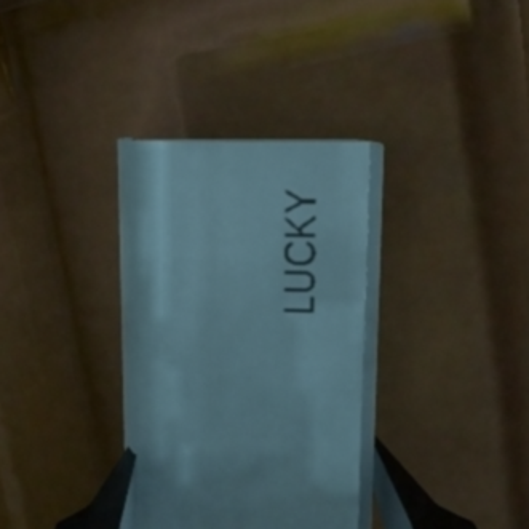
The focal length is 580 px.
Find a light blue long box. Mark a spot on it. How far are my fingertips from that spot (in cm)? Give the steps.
Where the fingertips would meet: pixel (253, 434), depth ≈ 15.0 cm
Light blue long box: pixel (288, 518), depth ≈ 12.8 cm
Forward = object depth - fingertip depth = 12.8 - 15.0 = -2.2 cm
Right of the fingertips ≈ 0.6 cm
Down from the fingertips ≈ 0.9 cm
Straight-line distance = √(forward² + right² + down²) = √((-2.2)² + 0.6² + 0.9²) = 2.5 cm
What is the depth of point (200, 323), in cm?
12.4
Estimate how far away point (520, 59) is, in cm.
13.4
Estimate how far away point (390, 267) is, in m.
0.15
